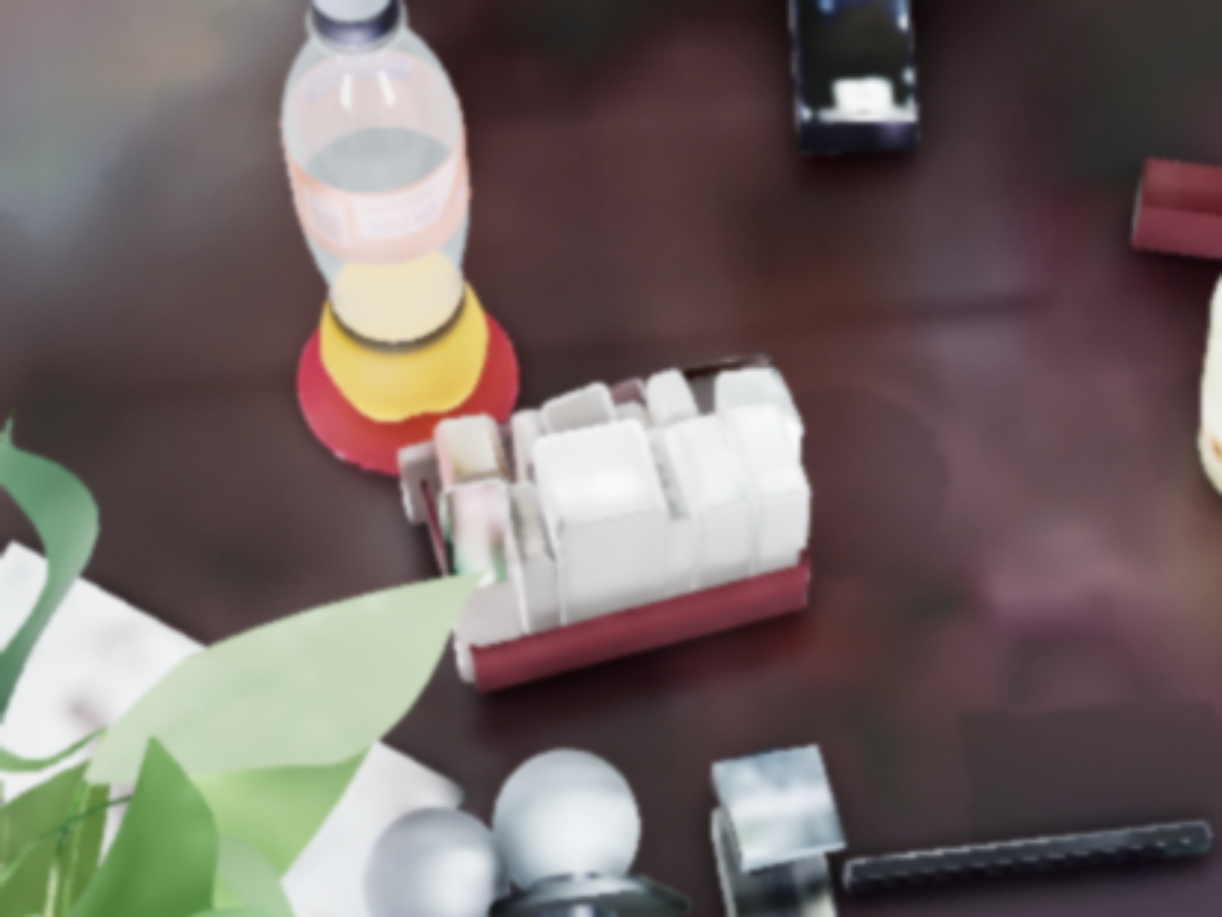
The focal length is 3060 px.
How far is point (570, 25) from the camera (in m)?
1.348
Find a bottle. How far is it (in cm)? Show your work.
Position in the image: (401, 277)
Edges: (302, 224), (468, 203)
Size in the image = sqrt((468 - 302)**2 + (224 - 203)**2) = 167 px
Real size ~ 6.1 cm
Depth = focal length * real size / size in the image = 3060 * 6.1 / 167 = 111.8 cm
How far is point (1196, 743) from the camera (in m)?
1.200
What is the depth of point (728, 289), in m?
1.287
